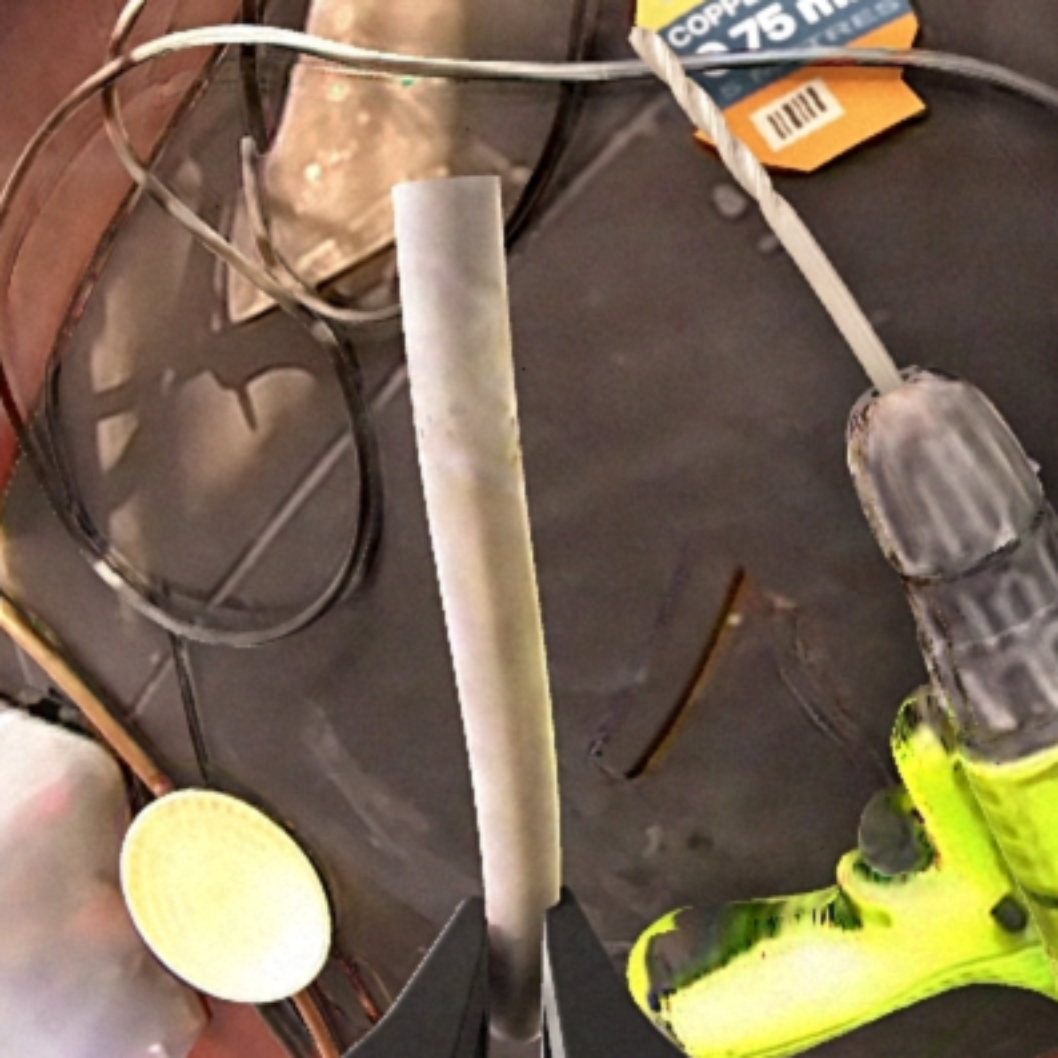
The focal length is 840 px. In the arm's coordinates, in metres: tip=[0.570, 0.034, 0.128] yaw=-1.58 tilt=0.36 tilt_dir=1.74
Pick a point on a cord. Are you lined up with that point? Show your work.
Cord: at (243, 33)
Going straight down, the gripper lands at: (692, 577)
Offset right in the picture ≈ -0.097 m
Offset up in the picture ≈ 0.128 m
Picture right, in the arm's axes = (cos(yaw), sin(yaw)) = (cos(-1.58), sin(-1.58)) = (-0.009, -1.000)
Picture up, in the arm's axes = (-sin(yaw), cos(yaw)) = (1.000, -0.009)
Move = offset right × picture right + offset up × picture up = -0.097 × (-0.009, -1.000) + 0.128 × (1.000, -0.009) = (0.129, 0.096) m
New position = tip + move = (0.570, 0.034) + (0.129, 0.096) = (0.699, 0.130) m
Length of the move = √(0.129² + 0.096²) = 0.161 m
Lined up (within 0.02 m)? 0.161 ≥ 0.02, so no
